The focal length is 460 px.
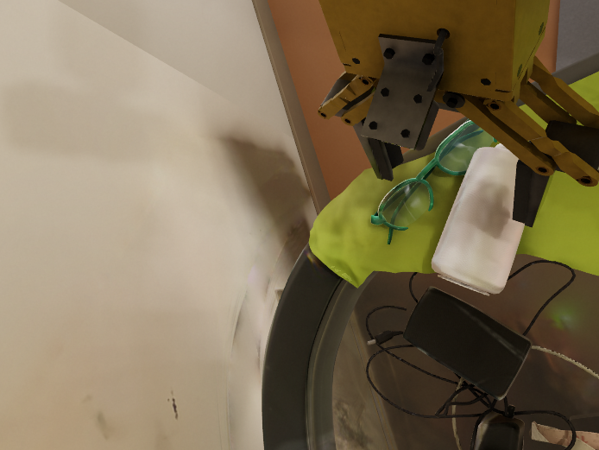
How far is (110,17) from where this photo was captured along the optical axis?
2.404 ft

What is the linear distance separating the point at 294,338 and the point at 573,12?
3.311 feet

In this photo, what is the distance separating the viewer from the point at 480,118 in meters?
0.229

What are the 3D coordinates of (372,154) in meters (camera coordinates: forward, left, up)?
(0.328, -0.050, 0.050)

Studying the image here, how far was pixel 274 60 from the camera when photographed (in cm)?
132.9

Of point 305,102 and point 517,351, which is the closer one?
point 517,351

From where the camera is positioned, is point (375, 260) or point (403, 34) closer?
point (403, 34)

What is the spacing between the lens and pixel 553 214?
38.3 cm

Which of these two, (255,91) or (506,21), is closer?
(506,21)

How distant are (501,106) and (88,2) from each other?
0.714 metres

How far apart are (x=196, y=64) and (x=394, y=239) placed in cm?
67.5

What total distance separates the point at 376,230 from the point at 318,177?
0.833 metres

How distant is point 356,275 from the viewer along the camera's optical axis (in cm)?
44.2

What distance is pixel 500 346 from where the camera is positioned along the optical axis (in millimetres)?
365

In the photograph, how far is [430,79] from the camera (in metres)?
0.206

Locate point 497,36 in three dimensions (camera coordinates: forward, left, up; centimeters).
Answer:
(17.5, -7.3, 7.0)

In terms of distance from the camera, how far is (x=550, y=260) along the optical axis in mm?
380
